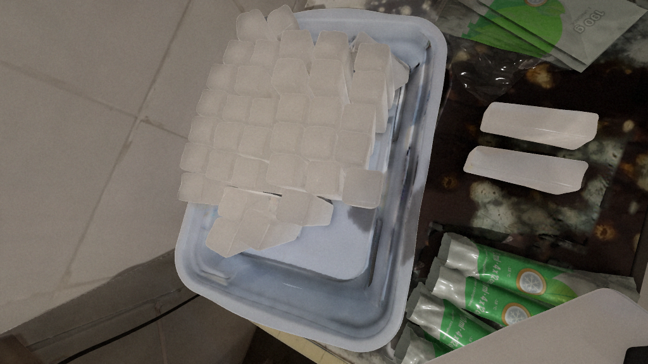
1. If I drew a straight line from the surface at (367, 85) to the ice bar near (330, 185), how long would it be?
About 13 cm apart.
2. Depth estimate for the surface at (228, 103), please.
Around 30 cm.
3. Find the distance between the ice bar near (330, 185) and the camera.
It's 24 cm away.
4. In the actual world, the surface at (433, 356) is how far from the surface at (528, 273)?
My estimate is 16 cm.
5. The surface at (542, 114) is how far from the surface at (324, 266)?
I get 39 cm.
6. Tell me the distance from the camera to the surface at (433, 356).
Looks like 27 cm.
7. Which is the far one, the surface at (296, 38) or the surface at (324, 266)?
The farther one is the surface at (324, 266).
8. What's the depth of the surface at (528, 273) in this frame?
Estimated at 26 cm.
